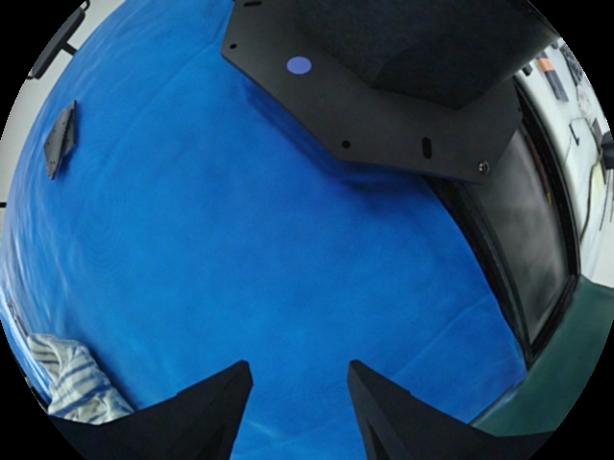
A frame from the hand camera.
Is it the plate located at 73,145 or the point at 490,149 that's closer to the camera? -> point at 490,149
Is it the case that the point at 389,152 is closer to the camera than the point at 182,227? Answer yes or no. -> yes
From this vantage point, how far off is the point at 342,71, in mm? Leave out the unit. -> 84
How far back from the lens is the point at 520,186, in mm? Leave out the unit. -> 141
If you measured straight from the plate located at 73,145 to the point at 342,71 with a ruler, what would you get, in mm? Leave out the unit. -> 239
